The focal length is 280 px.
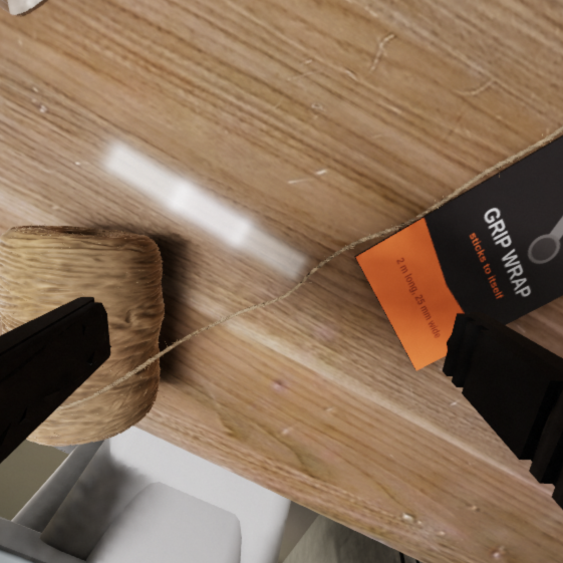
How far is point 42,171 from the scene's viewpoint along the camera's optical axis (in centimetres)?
17.0

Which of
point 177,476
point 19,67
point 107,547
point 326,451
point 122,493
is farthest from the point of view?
point 177,476

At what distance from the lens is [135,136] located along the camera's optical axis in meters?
0.164

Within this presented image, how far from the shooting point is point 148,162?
6.58 inches

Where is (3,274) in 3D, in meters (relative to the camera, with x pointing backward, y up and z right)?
(-0.118, 0.003, -0.116)

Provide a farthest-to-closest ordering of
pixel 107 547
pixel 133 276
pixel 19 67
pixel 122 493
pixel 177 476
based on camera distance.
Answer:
pixel 177 476 → pixel 122 493 → pixel 107 547 → pixel 19 67 → pixel 133 276

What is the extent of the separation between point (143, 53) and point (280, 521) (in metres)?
0.575

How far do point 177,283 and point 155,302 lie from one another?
0.033 metres

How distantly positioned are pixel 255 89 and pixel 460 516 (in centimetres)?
34.2

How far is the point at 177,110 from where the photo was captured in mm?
160

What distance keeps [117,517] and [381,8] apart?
571mm

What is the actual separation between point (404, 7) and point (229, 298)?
191 millimetres

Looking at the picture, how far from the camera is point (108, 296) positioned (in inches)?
5.05

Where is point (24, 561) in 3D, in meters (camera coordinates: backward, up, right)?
(-0.272, -0.266, -0.244)

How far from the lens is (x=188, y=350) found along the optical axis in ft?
0.644

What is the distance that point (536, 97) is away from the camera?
15.3 cm

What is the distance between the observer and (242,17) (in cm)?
14.8

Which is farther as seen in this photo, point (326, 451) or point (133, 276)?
point (326, 451)

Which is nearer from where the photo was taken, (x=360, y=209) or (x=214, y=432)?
(x=360, y=209)

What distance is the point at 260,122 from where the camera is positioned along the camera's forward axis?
0.160 m

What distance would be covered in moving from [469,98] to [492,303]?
12.3cm

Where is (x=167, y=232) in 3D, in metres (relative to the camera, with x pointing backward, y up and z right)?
(-0.177, 0.031, -0.073)

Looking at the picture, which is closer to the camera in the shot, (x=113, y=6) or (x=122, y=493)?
(x=113, y=6)
